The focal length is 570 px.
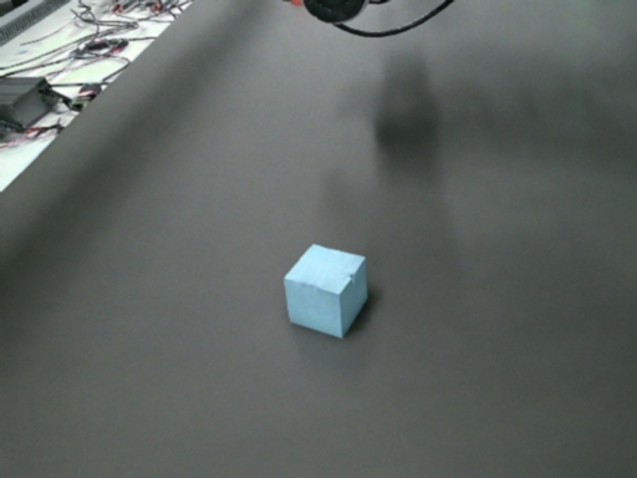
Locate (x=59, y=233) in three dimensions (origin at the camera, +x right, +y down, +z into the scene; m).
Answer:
(-0.338, -0.007, 0.738)

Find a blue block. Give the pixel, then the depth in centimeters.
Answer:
(325, 301), 53.4 centimeters

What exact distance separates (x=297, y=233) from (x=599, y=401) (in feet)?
1.209

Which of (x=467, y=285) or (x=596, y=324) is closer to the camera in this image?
(x=596, y=324)

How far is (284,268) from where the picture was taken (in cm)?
64.4

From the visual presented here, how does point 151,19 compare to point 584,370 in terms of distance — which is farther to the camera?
point 151,19

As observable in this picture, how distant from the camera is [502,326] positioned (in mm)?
548

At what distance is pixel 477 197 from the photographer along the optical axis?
721 millimetres

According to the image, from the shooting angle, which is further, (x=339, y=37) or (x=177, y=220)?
(x=339, y=37)

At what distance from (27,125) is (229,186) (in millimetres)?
464

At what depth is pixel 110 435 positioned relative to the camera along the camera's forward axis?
0.490 m

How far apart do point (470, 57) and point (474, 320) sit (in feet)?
2.258

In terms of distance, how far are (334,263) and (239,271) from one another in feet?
0.460

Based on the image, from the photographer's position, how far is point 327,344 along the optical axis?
0.550 m

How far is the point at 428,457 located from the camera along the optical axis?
0.449 metres

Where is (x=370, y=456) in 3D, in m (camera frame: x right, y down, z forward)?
(0.041, 0.174, 0.454)

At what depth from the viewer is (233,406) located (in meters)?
0.503

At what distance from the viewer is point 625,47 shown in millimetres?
1055
